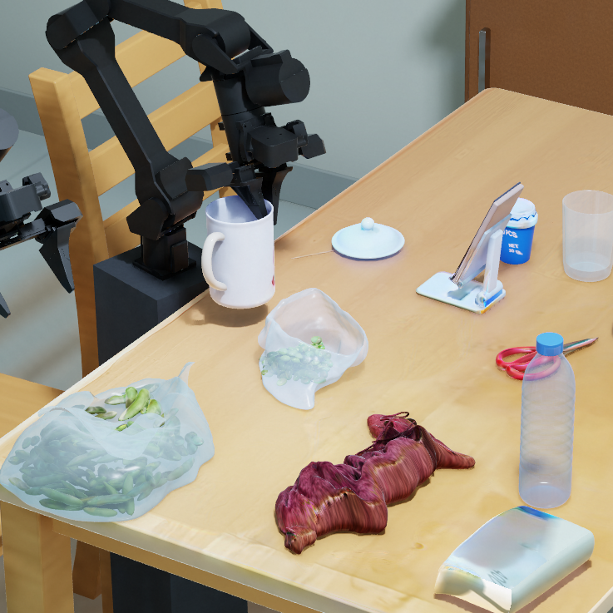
1. What depth does the camera see the phone located at [496, 209] at?
12.2 feet
2. Work out how far the maroon towel located at [303, 509] is from the camera's viewpoint.
10.9 feet
3. Which is at a greater distance from the camera, pixel [427, 152] or pixel [321, 561]?
pixel [427, 152]
